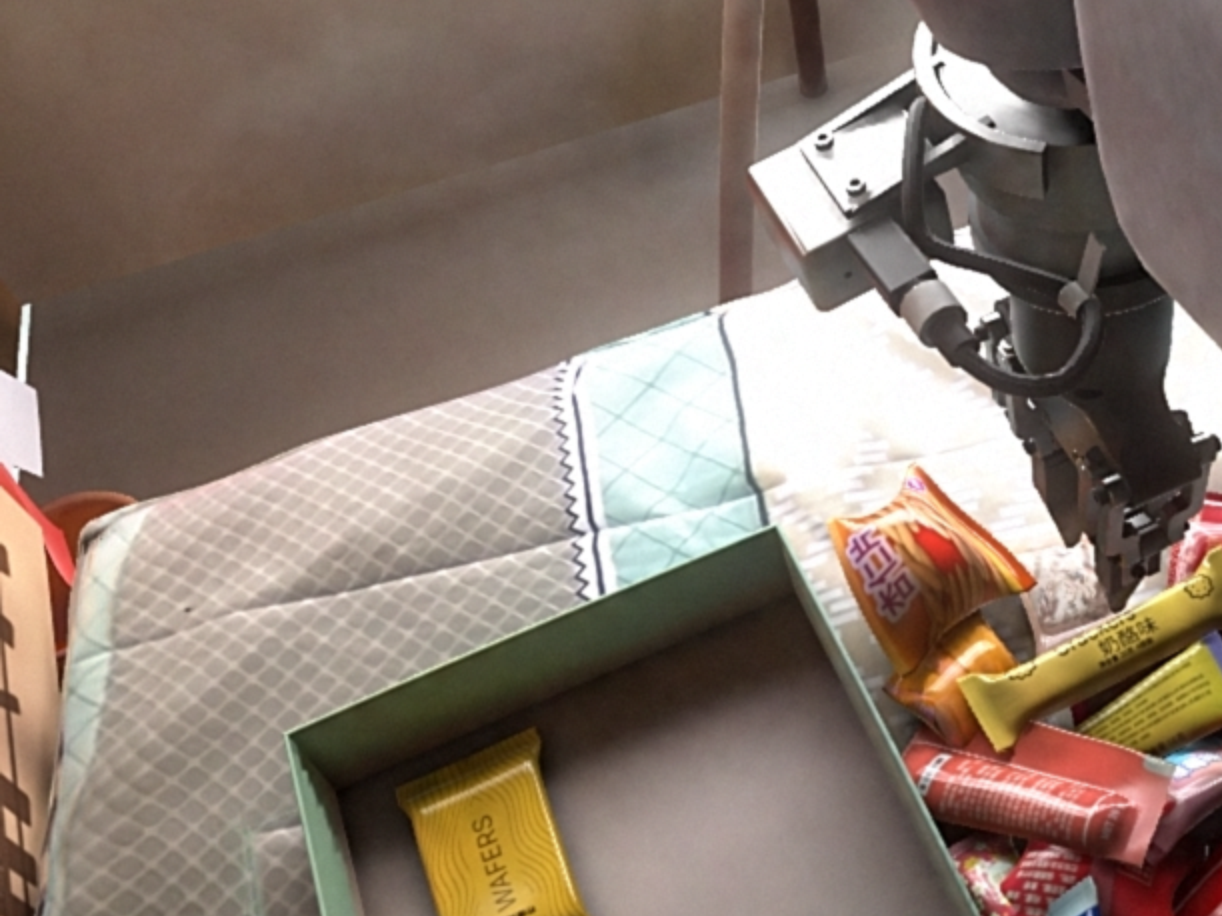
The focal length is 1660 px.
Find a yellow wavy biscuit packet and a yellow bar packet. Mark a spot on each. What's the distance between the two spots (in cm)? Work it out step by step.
Yellow wavy biscuit packet: pixel (517, 845), depth ≈ 66.6 cm
Yellow bar packet: pixel (1197, 695), depth ≈ 65.3 cm
Offset in the image plane ≈ 27.7 cm
Depth offset = 66.6 − 65.3 = 1.3 cm
Distance = √(offset in the image plane² + depth offset²) = √(27.7² + 1.3²) = 27.7 cm
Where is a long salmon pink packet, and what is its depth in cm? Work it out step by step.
Location: (1059, 805)
Edges: (1020, 837), (1047, 726)
Span in pixels = √((1047 − 1020)² + (837 − 726)²) = 114 px
True span ≈ 4.6 cm
Depth = focal length × true span / span in pixels = 1660 × 4.6 / 114 = 67.0 cm
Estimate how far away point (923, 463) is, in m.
0.771
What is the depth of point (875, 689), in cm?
70.5
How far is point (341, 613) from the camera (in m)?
0.778
